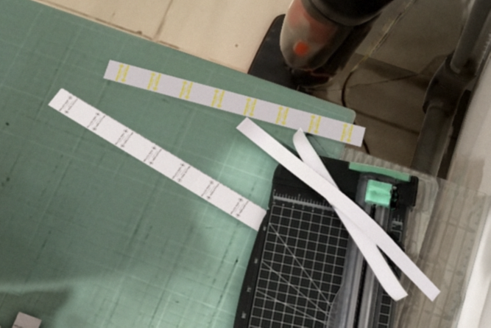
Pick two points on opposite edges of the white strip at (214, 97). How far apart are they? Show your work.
Physical span ≈ 27.9 cm
Endpoints: (106, 68), (362, 137)
Span in the image = √((362 - 106)² + (137 - 68)²) = 265 px
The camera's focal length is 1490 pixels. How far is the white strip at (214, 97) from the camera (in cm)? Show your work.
Depth = focal length · physical span / span in the image = 1490 · 27.9 / 265 = 156.9 cm
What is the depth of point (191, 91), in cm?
157.8
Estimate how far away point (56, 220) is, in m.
1.493
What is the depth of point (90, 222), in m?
1.495
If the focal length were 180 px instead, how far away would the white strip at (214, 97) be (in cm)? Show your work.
Depth = focal length · physical span / span in the image = 180 · 27.9 / 265 = 19.0 cm
